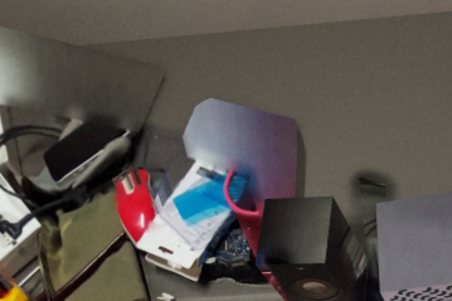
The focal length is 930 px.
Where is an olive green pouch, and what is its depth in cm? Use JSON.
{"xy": [79, 256], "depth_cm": 132.6}
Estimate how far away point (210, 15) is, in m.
1.68
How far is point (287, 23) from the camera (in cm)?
167.1
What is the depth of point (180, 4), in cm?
165.9
